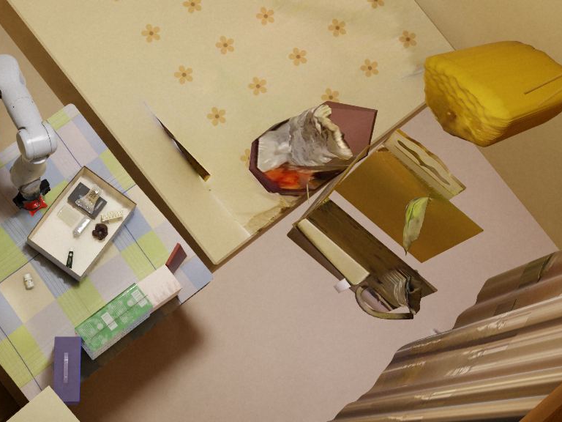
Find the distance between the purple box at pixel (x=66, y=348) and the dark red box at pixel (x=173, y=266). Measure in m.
0.54 metres.

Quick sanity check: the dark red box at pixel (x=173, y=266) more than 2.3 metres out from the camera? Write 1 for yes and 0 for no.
1

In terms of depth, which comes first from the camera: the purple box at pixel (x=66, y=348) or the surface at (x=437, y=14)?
The purple box at pixel (x=66, y=348).

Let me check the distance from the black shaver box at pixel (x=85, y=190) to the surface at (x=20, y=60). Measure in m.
1.12 metres.

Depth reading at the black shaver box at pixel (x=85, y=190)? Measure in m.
4.37 metres.

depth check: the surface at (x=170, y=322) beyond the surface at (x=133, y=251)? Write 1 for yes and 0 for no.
1

